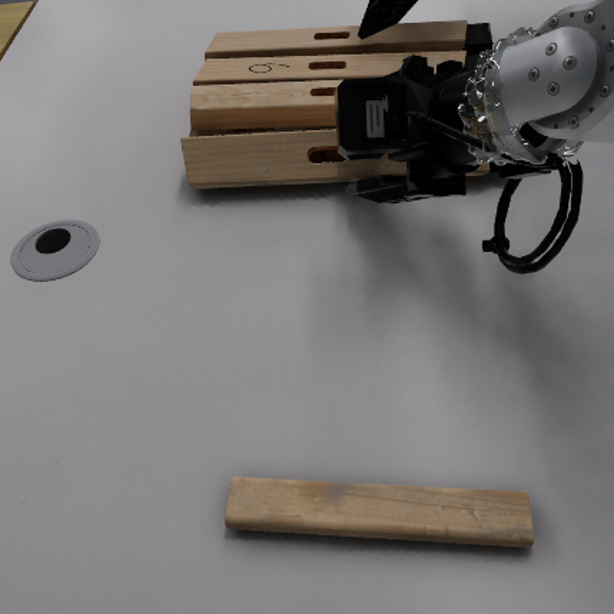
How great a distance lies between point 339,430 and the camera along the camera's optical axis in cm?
34.6

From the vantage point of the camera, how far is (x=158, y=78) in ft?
1.978

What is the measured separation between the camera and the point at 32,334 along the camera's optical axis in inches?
16.08

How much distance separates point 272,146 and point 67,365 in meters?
0.202

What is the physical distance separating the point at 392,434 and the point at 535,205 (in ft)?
0.666

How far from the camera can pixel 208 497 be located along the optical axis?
1.072ft

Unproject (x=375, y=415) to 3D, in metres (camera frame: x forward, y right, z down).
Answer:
(0.350, 0.036, 0.057)

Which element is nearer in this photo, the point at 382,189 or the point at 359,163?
the point at 382,189

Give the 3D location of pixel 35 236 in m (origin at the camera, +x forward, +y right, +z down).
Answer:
(0.468, -0.192, -0.049)

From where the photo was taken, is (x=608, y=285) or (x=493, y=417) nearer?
(x=493, y=417)

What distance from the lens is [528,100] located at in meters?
0.300

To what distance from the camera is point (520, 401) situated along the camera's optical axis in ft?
1.142

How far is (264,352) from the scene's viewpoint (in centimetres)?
38.4

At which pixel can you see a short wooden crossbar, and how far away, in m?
(480, 518), 0.297 m

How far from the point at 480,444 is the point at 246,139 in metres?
0.263

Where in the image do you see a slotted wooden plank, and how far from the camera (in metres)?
(317,96), 0.486 metres

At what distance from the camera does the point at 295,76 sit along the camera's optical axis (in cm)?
50.8

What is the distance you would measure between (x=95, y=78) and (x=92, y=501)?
42.7 centimetres

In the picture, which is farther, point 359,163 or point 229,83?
point 229,83
